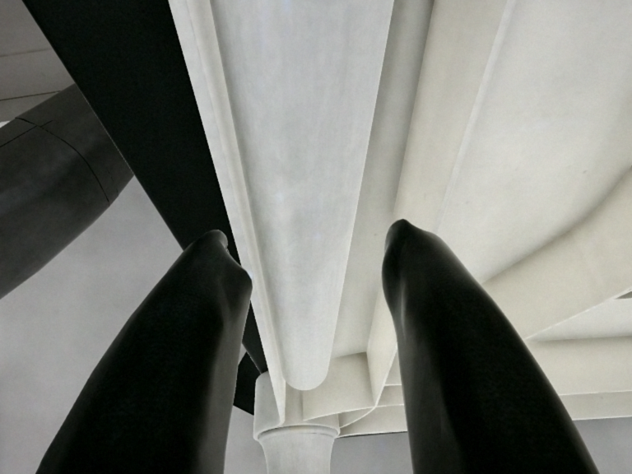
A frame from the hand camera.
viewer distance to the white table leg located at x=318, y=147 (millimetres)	98
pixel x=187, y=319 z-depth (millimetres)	62
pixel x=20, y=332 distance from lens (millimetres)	638
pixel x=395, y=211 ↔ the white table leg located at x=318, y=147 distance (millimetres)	81
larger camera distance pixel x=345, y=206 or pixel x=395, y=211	pixel x=395, y=211
